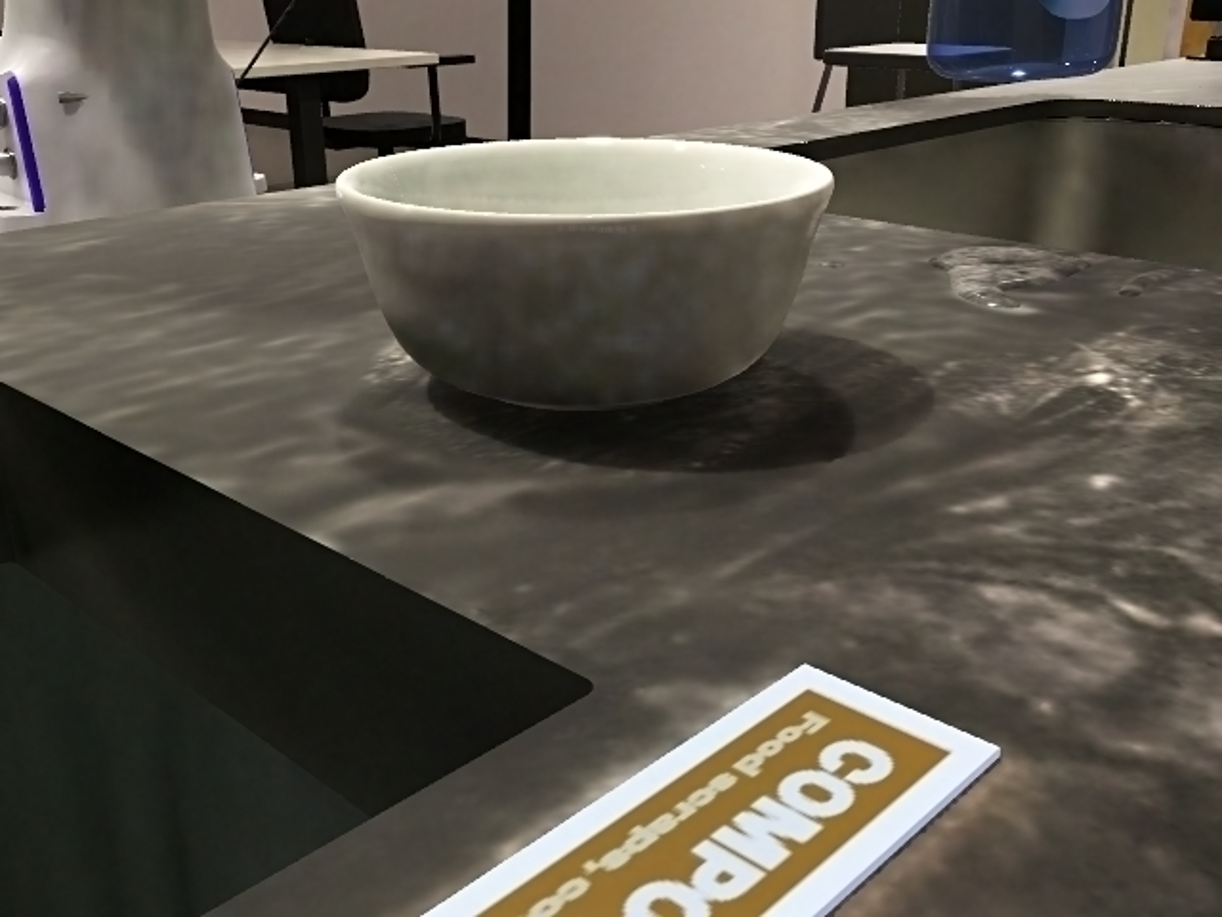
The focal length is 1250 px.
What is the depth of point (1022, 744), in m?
0.17
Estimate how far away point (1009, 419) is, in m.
0.29
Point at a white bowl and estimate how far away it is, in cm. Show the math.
Location: (636, 300)
Endpoints: (368, 275), (803, 275)
Apparent size = 803 − 368 = 435 px
Physical size ≈ 9.8 cm
Depth = focal length × physical size / apparent size = 1250 × 9.8 / 435 = 28.2 cm
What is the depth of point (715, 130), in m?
0.79
